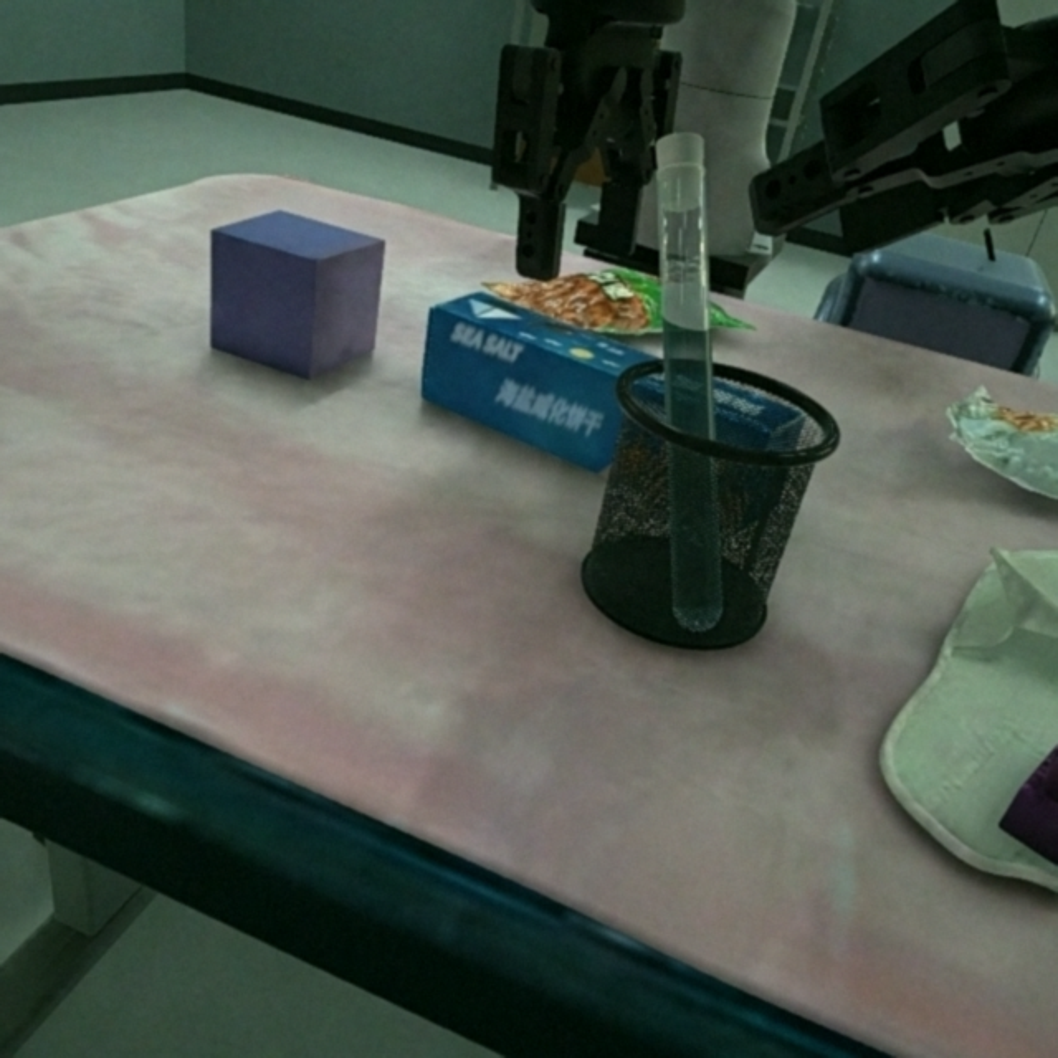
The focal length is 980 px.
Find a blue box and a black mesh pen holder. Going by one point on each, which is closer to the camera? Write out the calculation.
Blue box: at (551, 372), depth ≈ 52.0 cm
Black mesh pen holder: at (650, 609), depth ≈ 42.0 cm
Compare the depths: 42.0 < 52.0
Answer: black mesh pen holder
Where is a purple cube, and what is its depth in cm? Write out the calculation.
Pixel: (306, 308)
Edges: (209, 286), (378, 303)
Size in the image = √((378 − 209)² + (303 − 286)²) = 170 px
Real size ≈ 9.9 cm
Depth = focal length × real size ÷ size in the image = 980 × 9.9 ÷ 170 = 57.1 cm
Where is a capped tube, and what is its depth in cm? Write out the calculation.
Pixel: (680, 371)
Edges: (661, 303), (710, 301)
Size in the image = √((710 − 661)² + (303 − 301)²) = 49 px
Real size ≈ 2.0 cm
Depth = focal length × real size ÷ size in the image = 980 × 2.0 ÷ 49 = 40.0 cm
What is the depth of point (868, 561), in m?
0.497
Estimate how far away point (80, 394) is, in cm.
50.8
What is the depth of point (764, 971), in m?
0.279
